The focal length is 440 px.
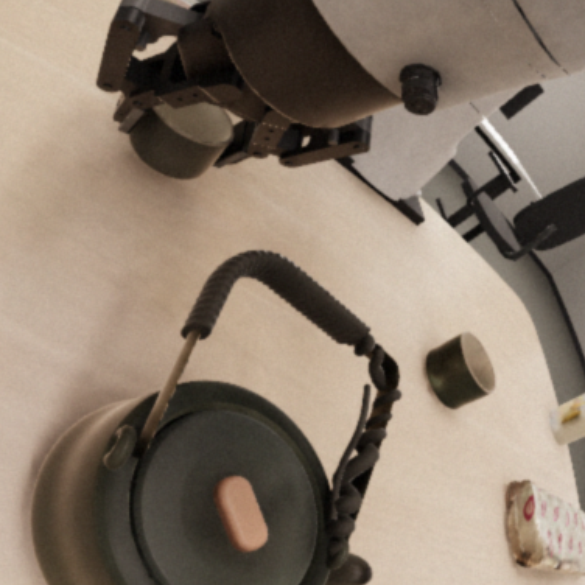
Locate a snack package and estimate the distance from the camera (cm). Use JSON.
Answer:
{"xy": [540, 537], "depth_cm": 30.6}

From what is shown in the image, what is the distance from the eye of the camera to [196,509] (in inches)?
3.98

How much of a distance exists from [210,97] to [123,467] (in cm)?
15.0

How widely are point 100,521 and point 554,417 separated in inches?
24.91

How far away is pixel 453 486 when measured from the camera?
0.305 meters

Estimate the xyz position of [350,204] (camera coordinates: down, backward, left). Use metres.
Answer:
(-0.086, -0.426, -0.058)

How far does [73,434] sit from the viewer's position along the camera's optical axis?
0.124 m

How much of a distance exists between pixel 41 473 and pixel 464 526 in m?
0.301

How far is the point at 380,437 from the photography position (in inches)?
5.48

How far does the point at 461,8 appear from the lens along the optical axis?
0.078 m

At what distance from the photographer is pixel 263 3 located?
0.114 meters

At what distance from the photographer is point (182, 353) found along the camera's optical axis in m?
0.111

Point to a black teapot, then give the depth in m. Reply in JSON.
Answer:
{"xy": [204, 553], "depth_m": 0.096}

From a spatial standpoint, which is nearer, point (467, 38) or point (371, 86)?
point (467, 38)

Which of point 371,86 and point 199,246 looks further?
point 199,246

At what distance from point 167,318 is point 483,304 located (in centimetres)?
47.7

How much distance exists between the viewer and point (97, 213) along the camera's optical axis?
21.3 cm

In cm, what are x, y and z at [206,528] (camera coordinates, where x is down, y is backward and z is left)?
(6.0, -10.0, 2.1)

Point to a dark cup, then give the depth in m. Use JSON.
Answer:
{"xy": [447, 374], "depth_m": 0.337}

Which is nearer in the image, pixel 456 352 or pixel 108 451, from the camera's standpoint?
pixel 108 451
